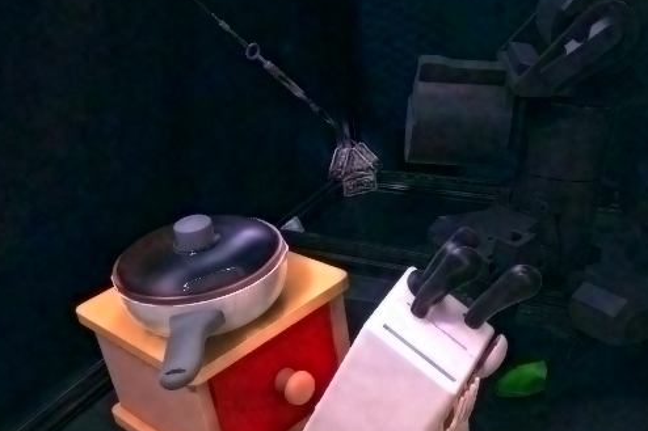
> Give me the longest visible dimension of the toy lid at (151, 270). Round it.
5 inches
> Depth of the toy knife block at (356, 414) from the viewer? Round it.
20 inches
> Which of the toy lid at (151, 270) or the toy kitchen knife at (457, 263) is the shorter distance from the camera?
the toy kitchen knife
